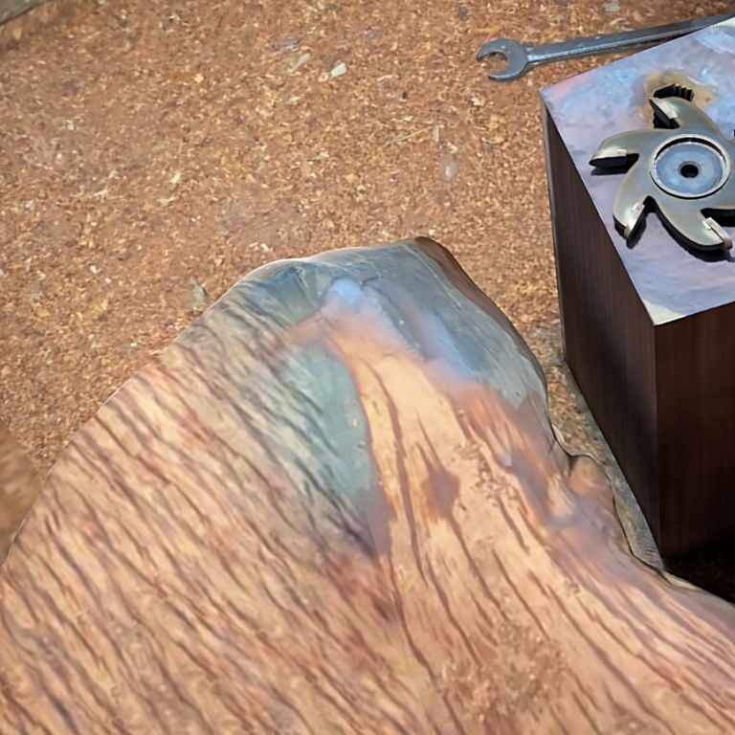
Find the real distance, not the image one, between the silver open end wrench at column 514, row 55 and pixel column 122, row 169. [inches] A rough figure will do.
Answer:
Approximately 10 inches.
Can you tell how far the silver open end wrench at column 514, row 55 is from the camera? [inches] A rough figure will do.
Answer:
Approximately 42 inches.
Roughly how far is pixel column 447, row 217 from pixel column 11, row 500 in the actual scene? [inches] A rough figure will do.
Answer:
Approximately 11 inches.
